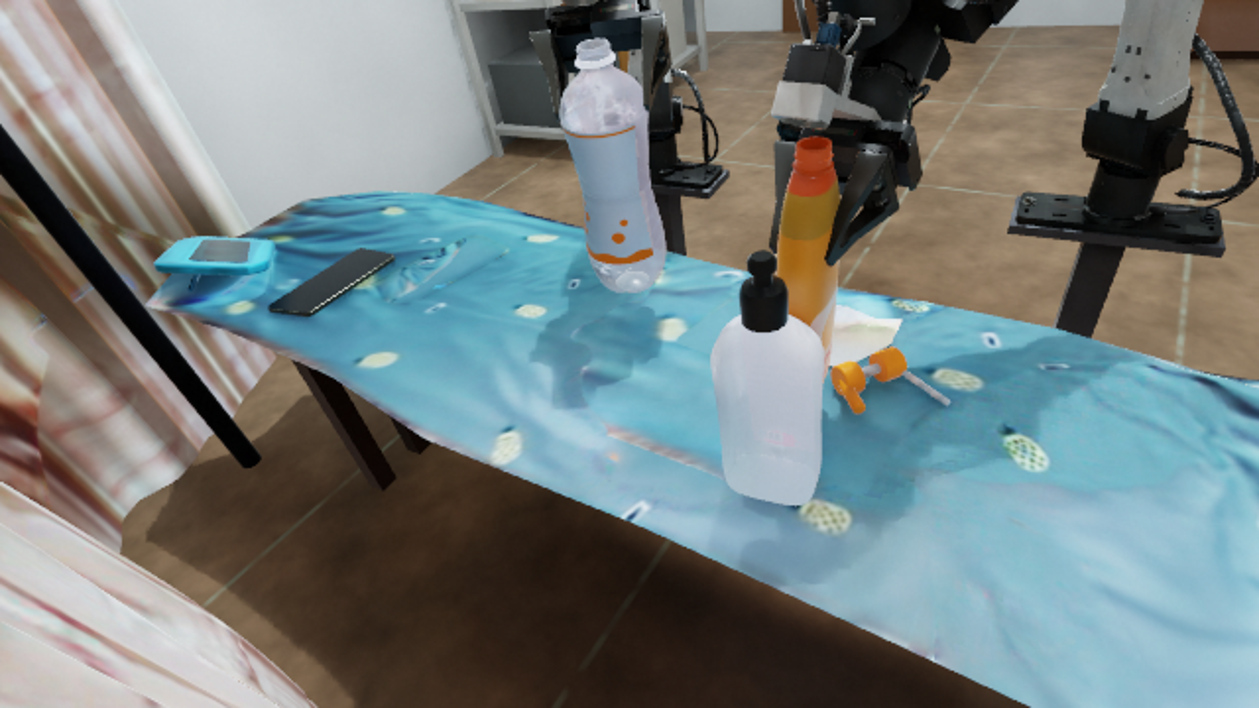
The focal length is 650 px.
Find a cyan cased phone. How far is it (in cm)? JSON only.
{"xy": [178, 256], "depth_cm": 97.9}
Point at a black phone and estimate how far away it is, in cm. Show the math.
Location: (317, 292)
Endpoints: (284, 314), (382, 251)
Size in pixels = sqrt((382 - 284)^2 + (314 - 251)^2) = 117 px
Physical size: about 17.0 cm
Distance from the camera = focal length * physical size / size in pixels = 650 * 17.0 / 117 = 94.4 cm
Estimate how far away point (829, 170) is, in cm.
44.4
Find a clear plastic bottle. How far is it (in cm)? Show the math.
Location: (610, 164)
Endpoints: (588, 39), (640, 290)
Size in pixels = sqrt((640 - 588)^2 + (290 - 39)^2) = 256 px
Physical size: about 26.2 cm
Distance from the camera = focal length * physical size / size in pixels = 650 * 26.2 / 256 = 66.5 cm
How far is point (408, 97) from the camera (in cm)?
210.8
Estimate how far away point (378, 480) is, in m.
1.21
